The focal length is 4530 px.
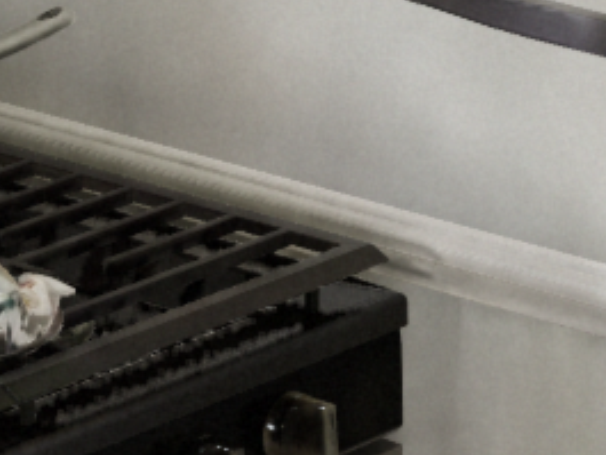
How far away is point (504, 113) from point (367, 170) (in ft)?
0.475

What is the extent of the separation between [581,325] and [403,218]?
0.173m

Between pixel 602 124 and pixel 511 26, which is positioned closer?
pixel 511 26

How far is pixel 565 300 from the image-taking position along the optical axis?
3.167 metres

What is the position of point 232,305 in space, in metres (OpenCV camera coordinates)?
(-0.048, 0.053, 3.061)

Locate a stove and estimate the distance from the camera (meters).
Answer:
(65, 360), 2.949 meters

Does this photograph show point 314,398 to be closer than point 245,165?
Yes

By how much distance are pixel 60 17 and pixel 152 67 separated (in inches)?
3.98

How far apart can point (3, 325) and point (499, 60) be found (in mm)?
461

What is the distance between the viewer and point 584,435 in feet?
10.485

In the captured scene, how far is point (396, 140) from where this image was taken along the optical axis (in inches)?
128.30

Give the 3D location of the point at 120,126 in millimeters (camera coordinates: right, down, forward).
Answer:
(-139, -77, 3448)

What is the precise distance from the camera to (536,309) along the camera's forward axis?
318.8 centimetres

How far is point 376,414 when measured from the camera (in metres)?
3.200

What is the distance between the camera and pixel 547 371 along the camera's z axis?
3.204m

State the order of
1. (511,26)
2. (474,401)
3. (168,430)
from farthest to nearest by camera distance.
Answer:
(474,401)
(168,430)
(511,26)

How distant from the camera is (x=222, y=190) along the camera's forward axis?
3.358m

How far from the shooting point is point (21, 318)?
2933mm
